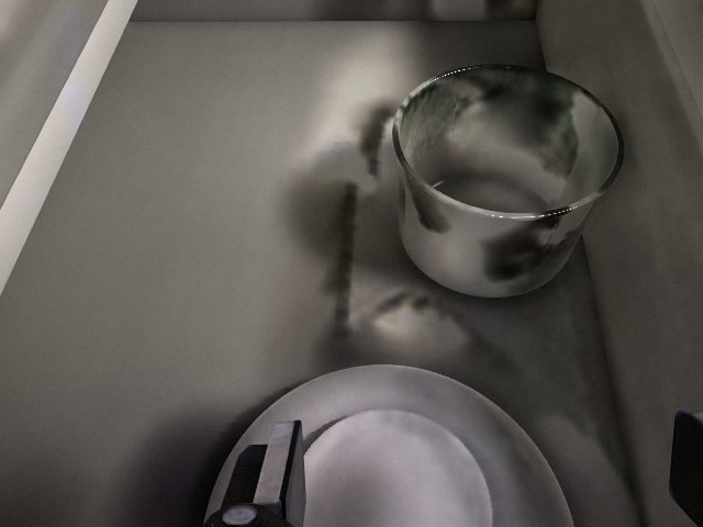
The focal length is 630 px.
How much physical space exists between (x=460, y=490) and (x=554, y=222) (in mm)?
122

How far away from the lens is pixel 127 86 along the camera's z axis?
1.480 feet

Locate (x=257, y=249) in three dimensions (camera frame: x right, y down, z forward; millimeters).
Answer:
(-54, -8, 358)

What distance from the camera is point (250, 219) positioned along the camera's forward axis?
37.2 centimetres

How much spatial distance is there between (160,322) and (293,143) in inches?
5.92

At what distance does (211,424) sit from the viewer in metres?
0.296

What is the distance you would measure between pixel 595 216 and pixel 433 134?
0.320 ft

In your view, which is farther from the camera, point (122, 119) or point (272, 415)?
point (122, 119)

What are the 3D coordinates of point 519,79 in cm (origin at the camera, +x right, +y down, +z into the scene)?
(8.8, -9.7, 33.4)

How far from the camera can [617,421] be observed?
294 millimetres

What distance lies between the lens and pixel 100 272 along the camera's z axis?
351 mm

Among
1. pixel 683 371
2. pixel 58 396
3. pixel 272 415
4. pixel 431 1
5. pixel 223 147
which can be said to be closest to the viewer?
pixel 683 371

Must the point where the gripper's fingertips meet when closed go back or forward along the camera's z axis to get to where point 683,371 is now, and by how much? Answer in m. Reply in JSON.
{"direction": "forward", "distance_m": 0.075}

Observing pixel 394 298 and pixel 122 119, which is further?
pixel 122 119

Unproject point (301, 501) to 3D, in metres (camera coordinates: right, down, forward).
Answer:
(-0.011, 0.053, 0.139)

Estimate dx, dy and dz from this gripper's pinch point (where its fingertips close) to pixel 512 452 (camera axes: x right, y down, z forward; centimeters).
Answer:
(3.2, 3.2, 8.8)

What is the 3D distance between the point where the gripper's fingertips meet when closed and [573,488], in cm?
14.3

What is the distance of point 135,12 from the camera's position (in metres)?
0.497

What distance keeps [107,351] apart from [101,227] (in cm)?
8.7

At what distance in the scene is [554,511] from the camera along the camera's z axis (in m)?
0.243

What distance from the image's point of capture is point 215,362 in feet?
1.036

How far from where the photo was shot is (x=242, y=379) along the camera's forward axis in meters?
0.310

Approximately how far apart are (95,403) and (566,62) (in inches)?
13.40

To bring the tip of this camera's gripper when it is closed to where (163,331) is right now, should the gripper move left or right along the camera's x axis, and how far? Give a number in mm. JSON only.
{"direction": "left", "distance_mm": 131}

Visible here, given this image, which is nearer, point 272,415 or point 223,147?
point 272,415

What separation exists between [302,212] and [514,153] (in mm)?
129

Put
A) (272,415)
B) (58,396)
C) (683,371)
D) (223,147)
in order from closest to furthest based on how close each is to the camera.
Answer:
1. (683,371)
2. (272,415)
3. (58,396)
4. (223,147)
